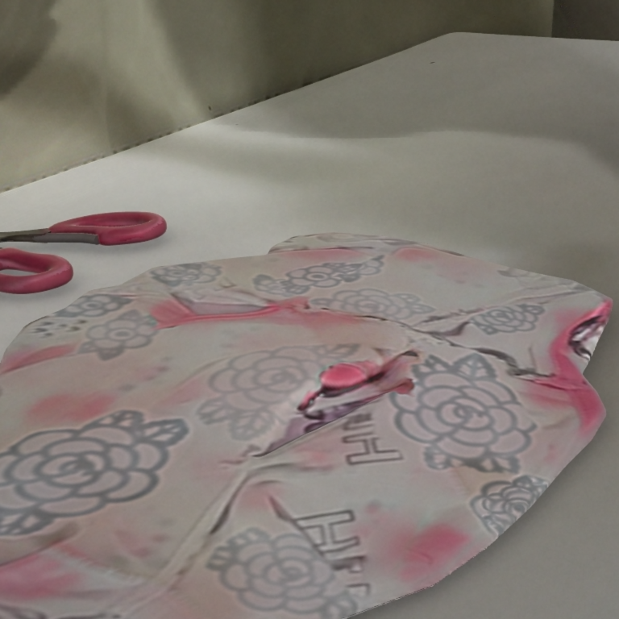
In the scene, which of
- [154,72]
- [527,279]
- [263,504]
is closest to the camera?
[263,504]

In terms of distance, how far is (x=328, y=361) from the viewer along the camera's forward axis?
379 mm

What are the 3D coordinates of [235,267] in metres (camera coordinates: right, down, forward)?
(-0.027, -0.015, 0.459)

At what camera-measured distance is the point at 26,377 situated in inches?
15.38

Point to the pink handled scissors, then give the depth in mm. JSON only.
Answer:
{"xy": [114, 222], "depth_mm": 559}

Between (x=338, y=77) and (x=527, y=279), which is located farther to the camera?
(x=338, y=77)

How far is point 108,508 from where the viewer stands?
0.320m

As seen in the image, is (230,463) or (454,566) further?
(230,463)

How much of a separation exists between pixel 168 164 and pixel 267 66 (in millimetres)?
150

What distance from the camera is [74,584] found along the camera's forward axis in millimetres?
294

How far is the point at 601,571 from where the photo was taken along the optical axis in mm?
297

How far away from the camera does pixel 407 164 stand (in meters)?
0.628

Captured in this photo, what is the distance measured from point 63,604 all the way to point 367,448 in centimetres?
9.2

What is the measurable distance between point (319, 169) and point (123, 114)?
12.8 cm

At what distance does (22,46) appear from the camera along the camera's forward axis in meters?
0.645

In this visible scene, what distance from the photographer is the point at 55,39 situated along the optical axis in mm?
660

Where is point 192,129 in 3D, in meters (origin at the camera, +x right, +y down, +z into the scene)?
(-0.068, -0.104, 0.729)

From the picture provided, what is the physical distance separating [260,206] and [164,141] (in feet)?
0.481
